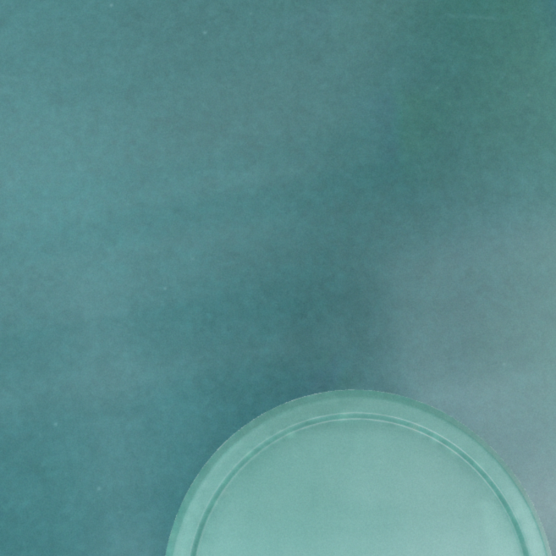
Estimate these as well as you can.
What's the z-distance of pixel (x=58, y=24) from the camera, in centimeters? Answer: 29
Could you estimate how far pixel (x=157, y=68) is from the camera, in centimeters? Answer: 29
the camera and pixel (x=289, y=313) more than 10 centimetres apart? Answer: yes
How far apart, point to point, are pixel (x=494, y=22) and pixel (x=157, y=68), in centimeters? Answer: 13
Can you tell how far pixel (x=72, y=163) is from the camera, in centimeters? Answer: 28
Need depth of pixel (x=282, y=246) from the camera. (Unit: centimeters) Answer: 27
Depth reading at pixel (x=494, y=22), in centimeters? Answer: 30
